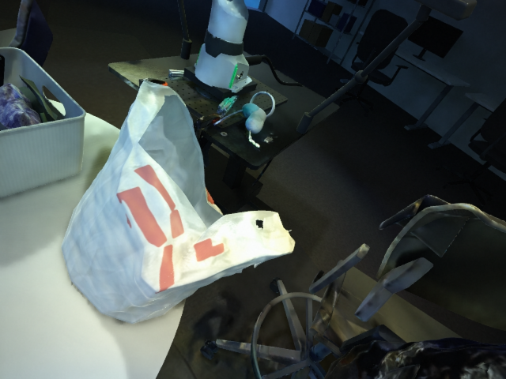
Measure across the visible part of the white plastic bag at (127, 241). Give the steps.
Physical size ≈ 31.5 cm
Edge pixels: (75, 285), (204, 177)
Size in pixels = √((204 - 75)² + (285 - 177)²) = 168 px
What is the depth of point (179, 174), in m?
0.672
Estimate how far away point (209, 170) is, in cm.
164.8
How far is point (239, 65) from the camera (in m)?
0.909
